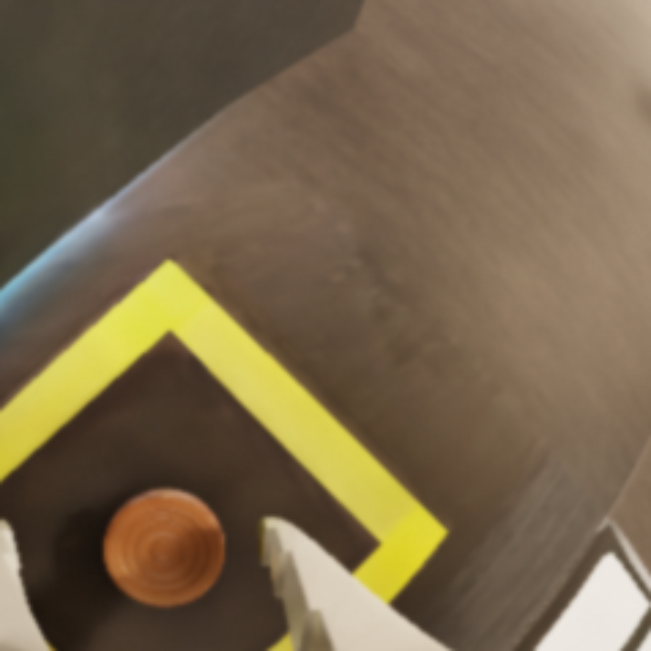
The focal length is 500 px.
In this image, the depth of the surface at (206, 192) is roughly six inches.
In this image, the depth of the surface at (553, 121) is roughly nine inches.
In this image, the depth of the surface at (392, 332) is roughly seven inches.
